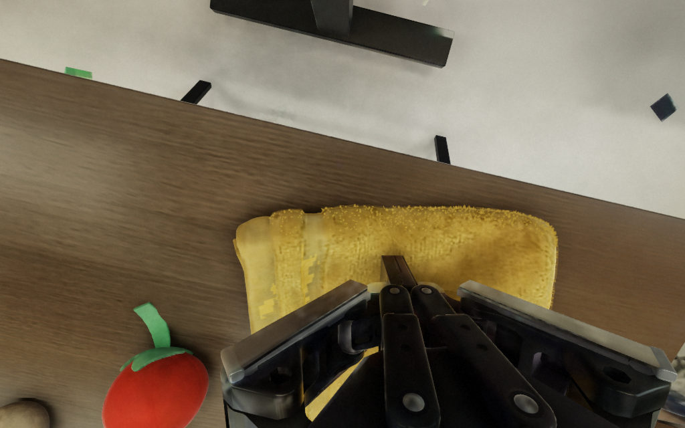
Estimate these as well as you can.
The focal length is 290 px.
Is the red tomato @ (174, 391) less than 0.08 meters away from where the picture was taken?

no

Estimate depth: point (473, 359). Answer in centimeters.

8.0 centimeters or so.

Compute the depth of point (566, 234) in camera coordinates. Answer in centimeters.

The depth is 18.1 centimeters.

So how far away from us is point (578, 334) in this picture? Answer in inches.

It's roughly 3.6 inches from the lens.

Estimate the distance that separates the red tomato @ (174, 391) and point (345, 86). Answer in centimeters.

Looks like 79.6 centimeters.

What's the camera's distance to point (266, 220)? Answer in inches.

6.5 inches, roughly.

